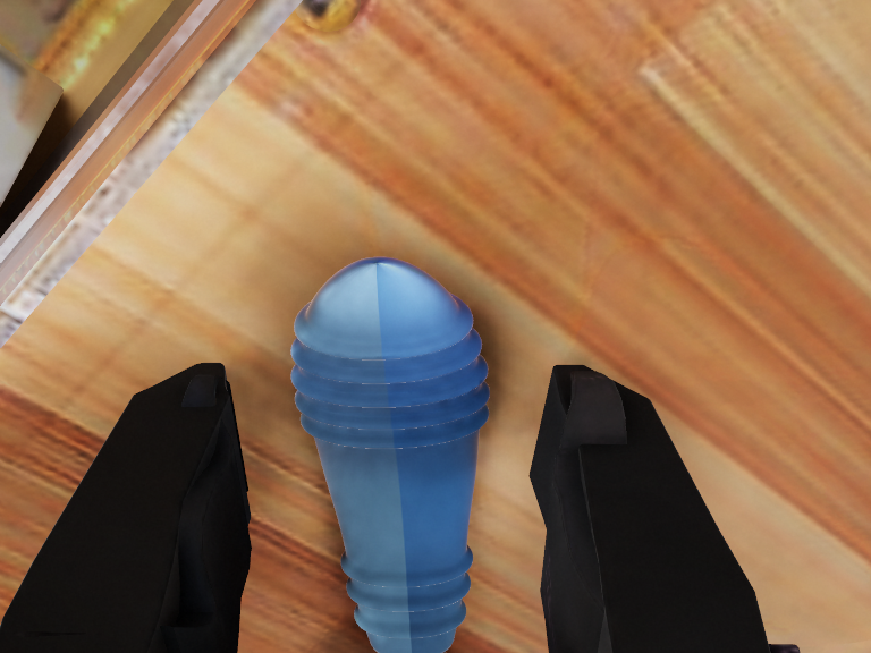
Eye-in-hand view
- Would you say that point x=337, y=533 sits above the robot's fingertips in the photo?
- No.
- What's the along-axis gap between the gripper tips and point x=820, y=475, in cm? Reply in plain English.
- Only counting the approach direction, point x=820, y=475 is forward of the fingertip plane by 1.3 centimetres.
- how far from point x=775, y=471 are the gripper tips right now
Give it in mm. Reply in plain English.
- The Euclidean distance from the gripper fingertips to point x=775, y=471 is 62 millimetres.
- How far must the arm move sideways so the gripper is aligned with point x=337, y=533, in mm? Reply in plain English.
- The sideways correction needed to align the end effector with point x=337, y=533 is 11 millimetres left.
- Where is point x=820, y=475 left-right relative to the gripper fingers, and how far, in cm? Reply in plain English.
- The left/right displacement of point x=820, y=475 relative to the tool tip is 6.4 centimetres right.
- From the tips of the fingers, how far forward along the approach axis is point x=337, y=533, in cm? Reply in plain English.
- The forward distance from the fingertips along the approach axis to point x=337, y=533 is 1.3 centimetres.
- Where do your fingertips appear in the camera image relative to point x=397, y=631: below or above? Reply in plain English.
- In the camera image, the fingertips are above point x=397, y=631.
